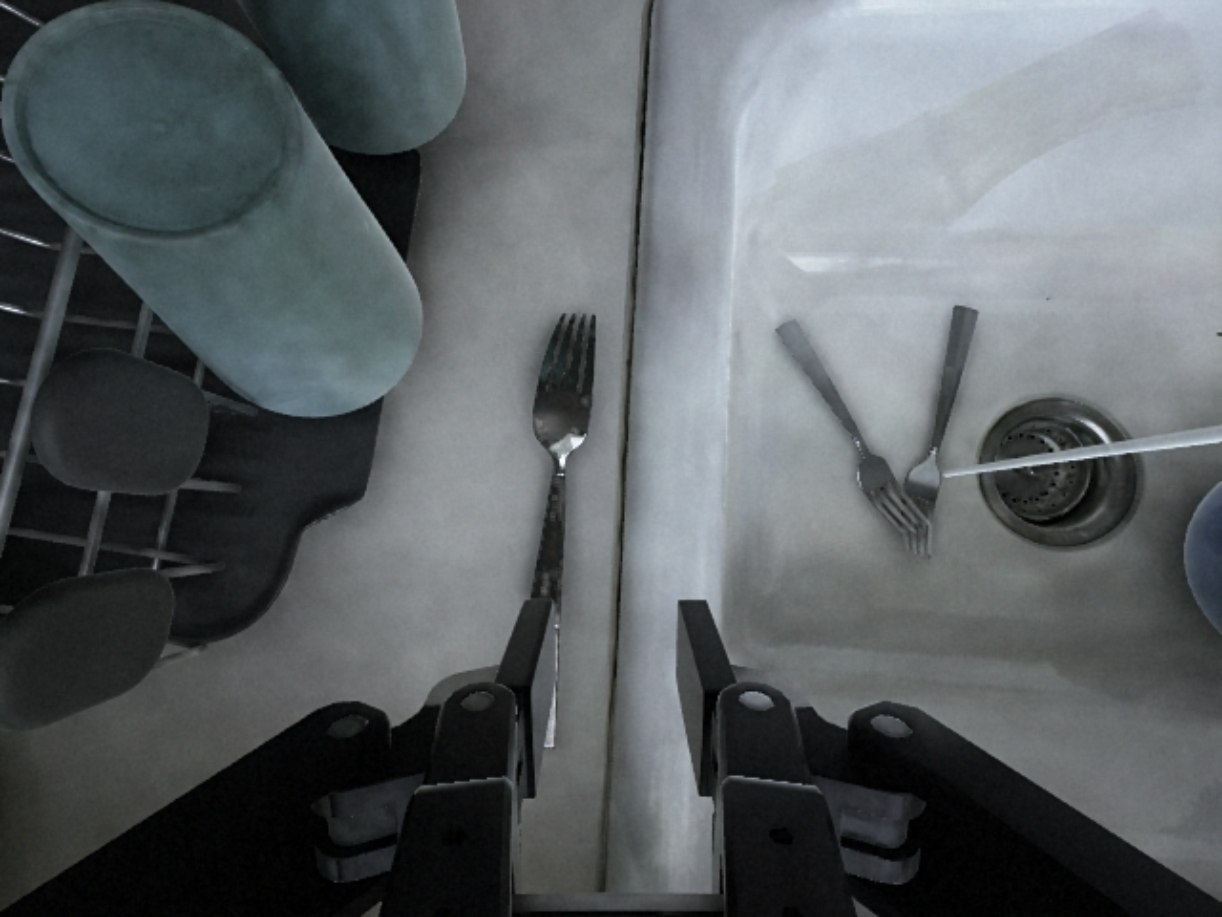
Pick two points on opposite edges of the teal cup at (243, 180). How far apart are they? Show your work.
Actual span ≈ 6.1 cm
Endpoints: (133, 288), (309, 117)
Span in pixels = √((309 - 133)² + (288 - 117)²) = 245 px
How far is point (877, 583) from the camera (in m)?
0.428
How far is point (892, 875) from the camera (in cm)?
8.1
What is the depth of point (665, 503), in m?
0.244
